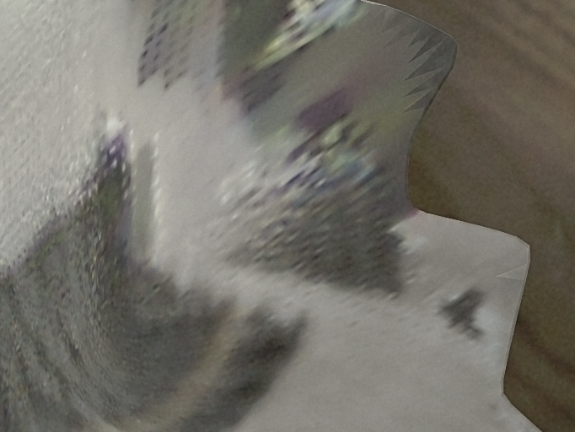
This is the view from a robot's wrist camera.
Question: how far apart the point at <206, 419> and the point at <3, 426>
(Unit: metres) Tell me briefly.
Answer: Best guess: 0.041 m.

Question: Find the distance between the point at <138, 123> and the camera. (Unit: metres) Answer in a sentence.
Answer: I'd say 0.127 m.

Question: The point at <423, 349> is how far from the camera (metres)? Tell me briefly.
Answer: Close to 0.128 m.

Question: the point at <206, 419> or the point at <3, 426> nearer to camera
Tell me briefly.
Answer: The point at <206, 419>, it seems.

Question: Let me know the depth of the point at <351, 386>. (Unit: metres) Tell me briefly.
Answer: 0.128 m or so.

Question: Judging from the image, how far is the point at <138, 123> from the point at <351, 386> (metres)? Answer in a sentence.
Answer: I get 0.045 m.

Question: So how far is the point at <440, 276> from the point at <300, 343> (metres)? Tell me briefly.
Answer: Roughly 0.020 m in a straight line.

